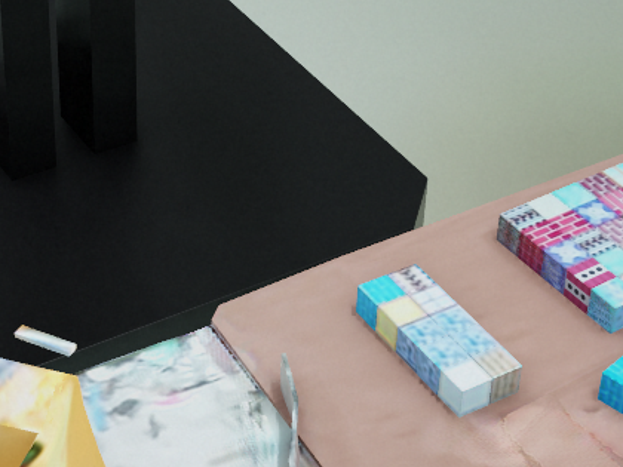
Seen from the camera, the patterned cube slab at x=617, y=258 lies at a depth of 1.06 meters.
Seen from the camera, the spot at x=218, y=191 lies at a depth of 1.83 meters.
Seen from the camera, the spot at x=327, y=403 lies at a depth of 0.98 meters.
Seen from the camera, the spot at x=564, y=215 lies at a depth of 1.09 meters.
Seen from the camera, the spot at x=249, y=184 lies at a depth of 1.84 meters.
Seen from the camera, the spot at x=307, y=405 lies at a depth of 0.98 meters.
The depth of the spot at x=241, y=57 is 2.02 meters.
